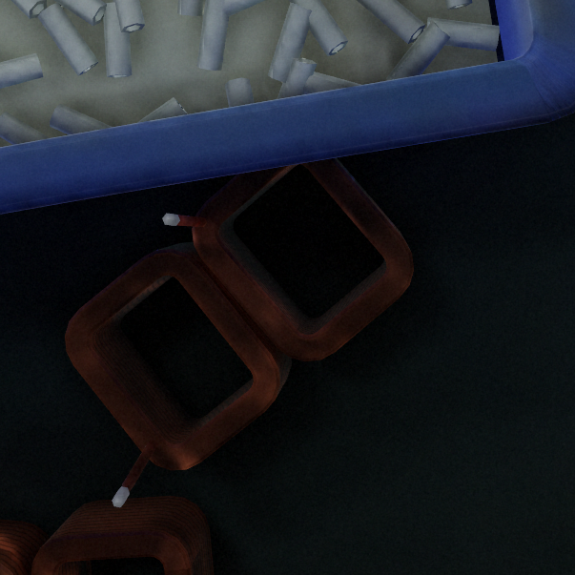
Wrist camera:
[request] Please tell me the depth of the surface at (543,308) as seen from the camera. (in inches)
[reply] 8.5 inches
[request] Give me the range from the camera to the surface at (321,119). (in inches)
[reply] 6.4 inches
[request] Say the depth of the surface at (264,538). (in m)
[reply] 0.223 metres
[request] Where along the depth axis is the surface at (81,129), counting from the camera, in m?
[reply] 0.182 metres
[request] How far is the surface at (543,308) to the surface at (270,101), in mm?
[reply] 74 millimetres
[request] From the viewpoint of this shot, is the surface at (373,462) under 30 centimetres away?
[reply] yes
